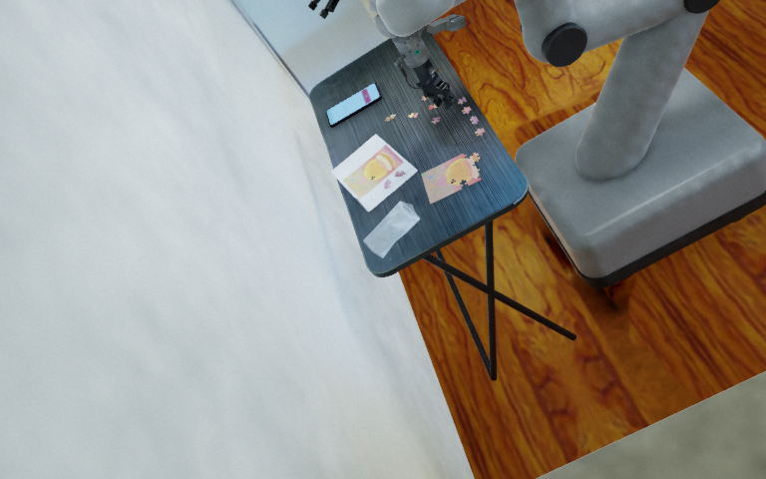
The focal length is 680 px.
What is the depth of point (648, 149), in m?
1.899
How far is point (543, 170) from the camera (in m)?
2.034
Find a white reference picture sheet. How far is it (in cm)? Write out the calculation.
Location: (374, 169)
Edge pixels: (349, 192), (396, 151)
Size in the image = √((396 - 349)² + (192 - 151)²) = 62 px
Physical size ≈ 15.2 cm
Depth = focal length × physical size / size in the image = 680 × 15.2 / 62 = 166.7 cm
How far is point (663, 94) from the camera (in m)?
1.742
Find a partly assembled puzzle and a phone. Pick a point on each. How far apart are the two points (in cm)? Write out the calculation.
Partly assembled puzzle: at (446, 172), depth ≈ 154.1 cm
Phone: at (347, 111), depth ≈ 184.4 cm
Offset across the image ≈ 30.7 cm
Depth offset = 184.4 - 154.1 = 30.3 cm
Distance = √(offset across the image² + depth offset²) = √(30.7² + 30.3²) = 43.1 cm
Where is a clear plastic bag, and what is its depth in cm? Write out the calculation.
Location: (395, 227)
Edge pixels: (371, 250), (412, 207)
Size in the image = √((412 - 371)² + (250 - 207)²) = 59 px
Physical size ≈ 13.4 cm
Depth = focal length × physical size / size in the image = 680 × 13.4 / 59 = 154.4 cm
